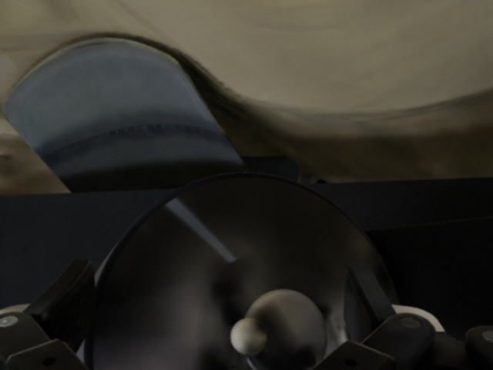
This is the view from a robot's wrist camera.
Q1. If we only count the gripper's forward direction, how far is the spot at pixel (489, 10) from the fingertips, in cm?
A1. 25.7cm from the fingertips.

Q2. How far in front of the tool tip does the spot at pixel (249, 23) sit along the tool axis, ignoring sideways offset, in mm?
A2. Around 336mm to go.

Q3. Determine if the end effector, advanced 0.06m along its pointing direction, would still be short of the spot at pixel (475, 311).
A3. No.

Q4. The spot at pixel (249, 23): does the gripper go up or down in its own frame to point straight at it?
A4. The gripper should go up.

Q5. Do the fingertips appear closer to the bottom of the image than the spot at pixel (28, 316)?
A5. No.

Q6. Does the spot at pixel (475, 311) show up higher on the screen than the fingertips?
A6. No.

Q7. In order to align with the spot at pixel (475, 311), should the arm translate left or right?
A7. From what I can see, right.

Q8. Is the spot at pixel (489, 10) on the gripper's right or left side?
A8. Right, judging by the image.

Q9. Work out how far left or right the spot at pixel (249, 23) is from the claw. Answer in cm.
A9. Roughly 1.2cm to the right.

